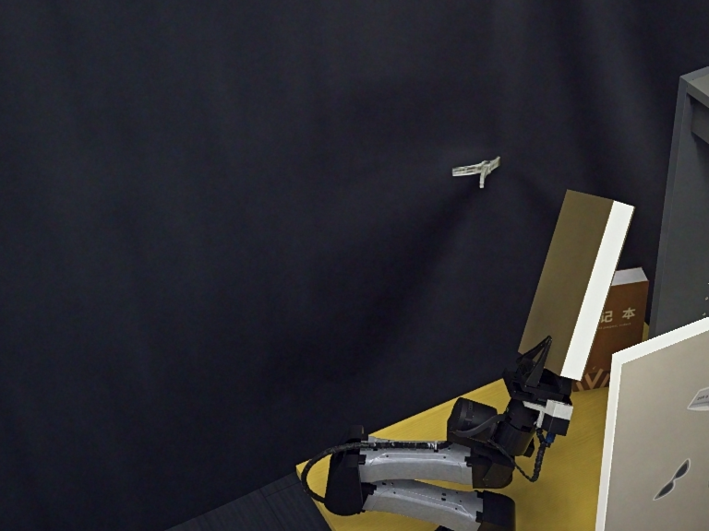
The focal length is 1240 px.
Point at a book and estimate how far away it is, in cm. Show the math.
Location: (562, 319)
Endpoints: (548, 369), (601, 197)
Size in the image = √((601 - 548)² + (369 - 197)²) = 180 px
Real size ≈ 26.5 cm
Distance = focal length × real size / size in the image = 1240 × 26.5 / 180 = 182.6 cm
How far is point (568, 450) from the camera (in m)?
2.343
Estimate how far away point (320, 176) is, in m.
2.719
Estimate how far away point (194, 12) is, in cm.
237.7
